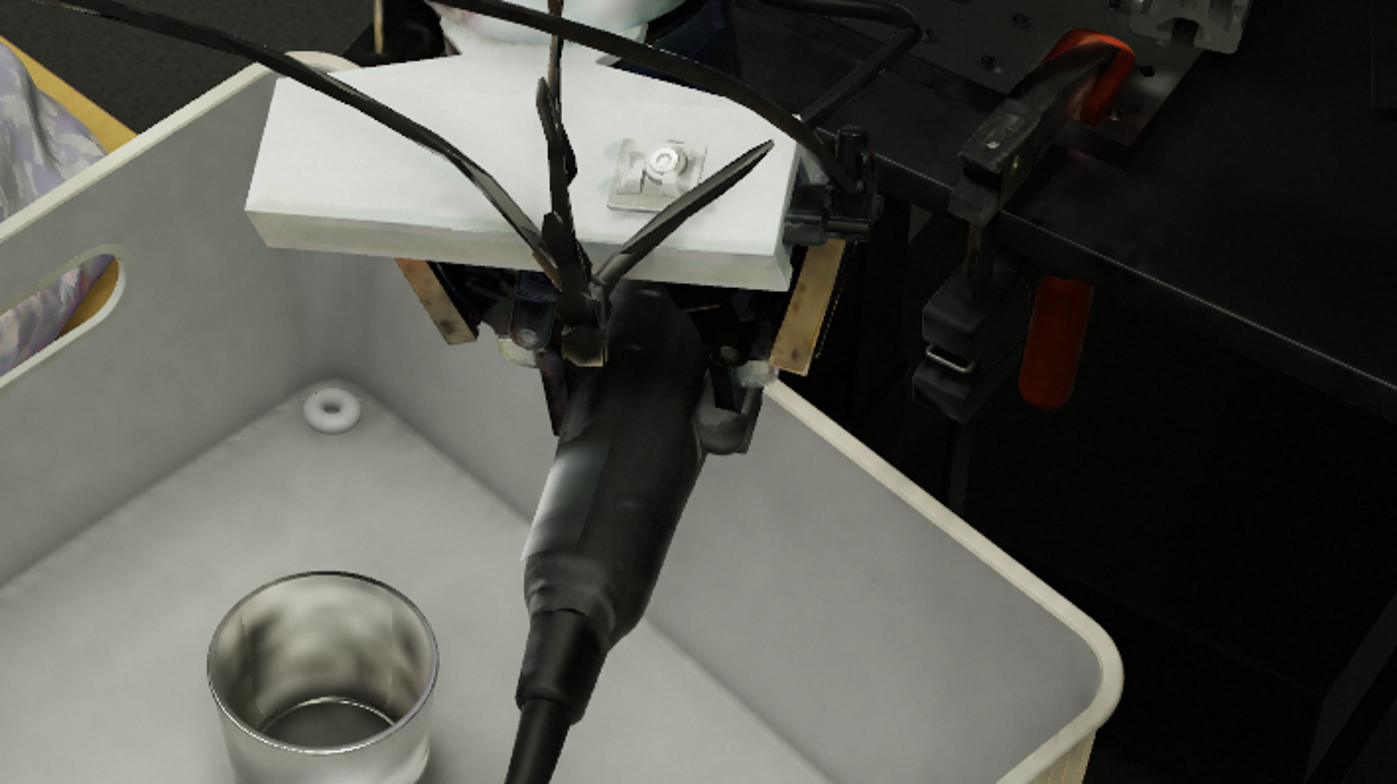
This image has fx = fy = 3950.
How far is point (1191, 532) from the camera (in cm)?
220.0
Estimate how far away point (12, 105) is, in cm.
148.8
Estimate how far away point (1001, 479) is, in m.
2.228
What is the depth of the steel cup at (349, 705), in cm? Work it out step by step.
Physical size ≈ 7.0 cm
Opposite edges: (217, 705), (433, 705)
Size in pixels = 433 - 217 = 216 px
Distance from the camera = focal length · physical size / size in pixels = 3950 · 7.0 / 216 = 128.0 cm
